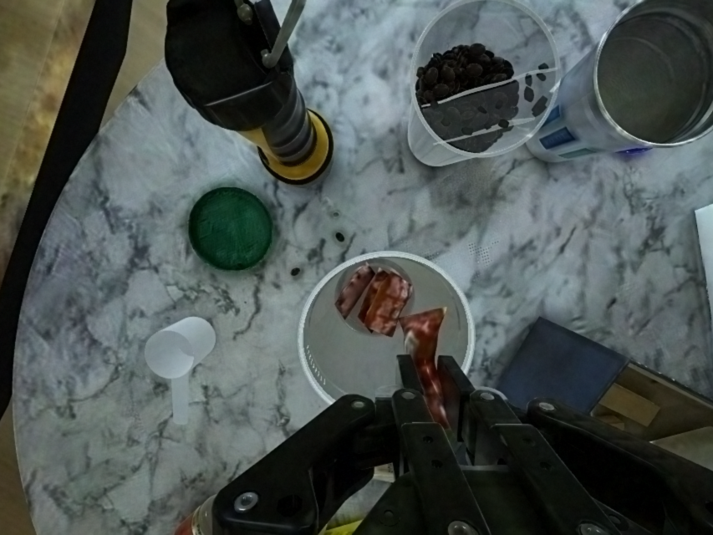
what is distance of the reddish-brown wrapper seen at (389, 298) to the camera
about 12.7 inches
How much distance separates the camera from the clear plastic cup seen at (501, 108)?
about 8.2 inches
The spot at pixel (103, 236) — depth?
about 13.4 inches
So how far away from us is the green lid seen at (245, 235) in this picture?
about 13.3 inches
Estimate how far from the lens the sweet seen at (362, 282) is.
about 13.1 inches
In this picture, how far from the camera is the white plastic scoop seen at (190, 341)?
about 11.9 inches
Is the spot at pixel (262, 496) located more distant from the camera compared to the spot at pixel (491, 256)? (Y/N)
N
